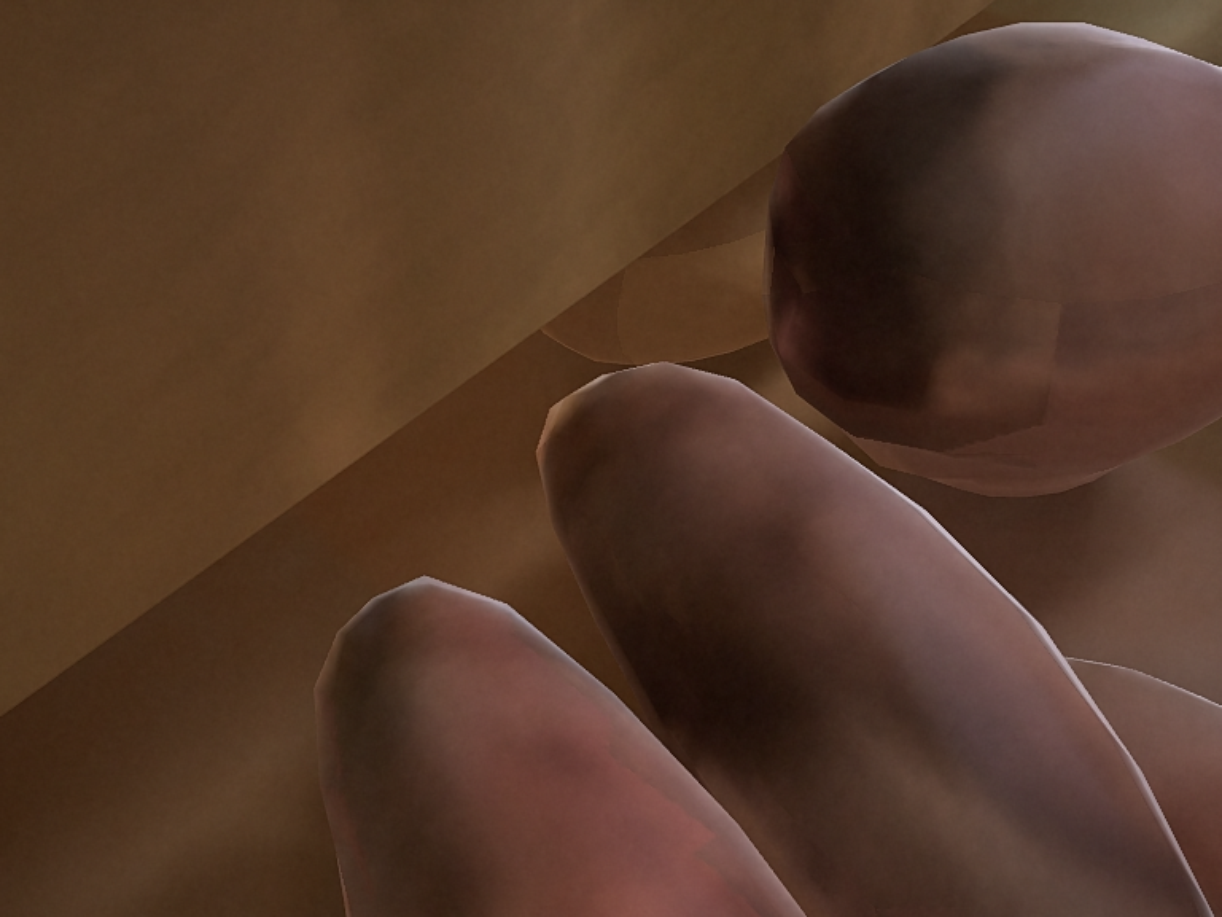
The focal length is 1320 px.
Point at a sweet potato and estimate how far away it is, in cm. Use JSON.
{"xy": [972, 327], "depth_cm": 23.4}
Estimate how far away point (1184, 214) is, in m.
0.24
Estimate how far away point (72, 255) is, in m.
0.18
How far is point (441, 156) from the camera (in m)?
0.22
